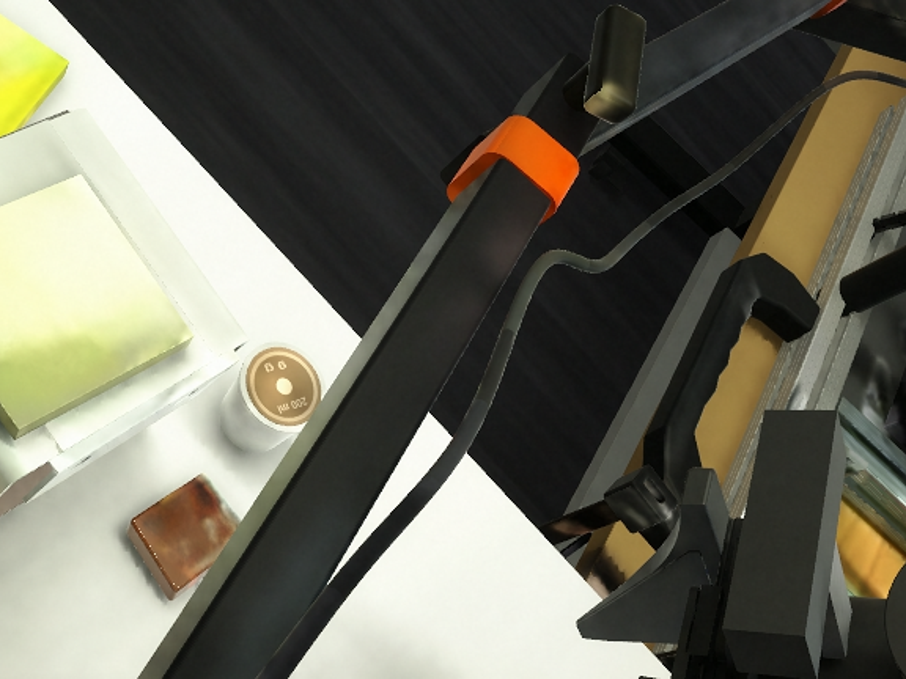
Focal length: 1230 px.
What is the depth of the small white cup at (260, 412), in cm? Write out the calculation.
Actual size ≈ 6.0 cm
Opposite edges: (238, 446), (302, 350)
Apparent size = √((302 − 238)² + (446 − 350)²) = 115 px
Distance = focal length × actual size / apparent size = 1230 × 6.0 / 115 = 64.2 cm
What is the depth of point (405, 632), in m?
0.647
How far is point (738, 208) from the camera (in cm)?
191.9
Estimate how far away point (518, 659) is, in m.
0.677
